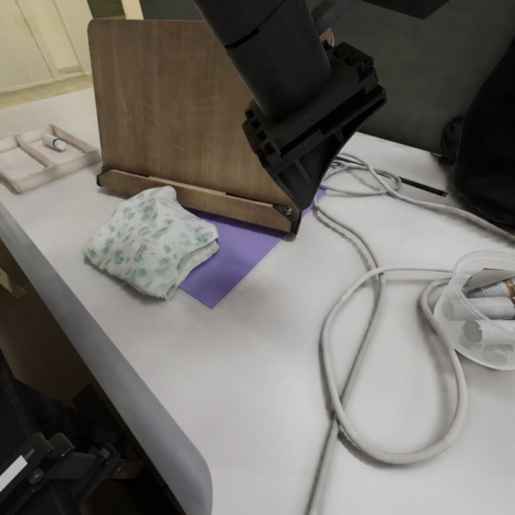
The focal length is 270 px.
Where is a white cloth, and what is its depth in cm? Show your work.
Pixel: (152, 241)
Edge pixels: (120, 278), (184, 209)
Apparent span = √((184 - 120)² + (278 - 209)²) = 94 px
Physical span ≈ 14.2 cm
Distance from the camera = focal length × physical span / apparent span = 270 × 14.2 / 94 = 40.8 cm
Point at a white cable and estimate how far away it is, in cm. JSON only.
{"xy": [360, 355], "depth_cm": 29.6}
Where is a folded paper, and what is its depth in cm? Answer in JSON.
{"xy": [483, 276], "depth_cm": 31.2}
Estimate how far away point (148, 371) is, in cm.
29.7
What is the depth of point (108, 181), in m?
0.519
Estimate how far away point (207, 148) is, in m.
0.440
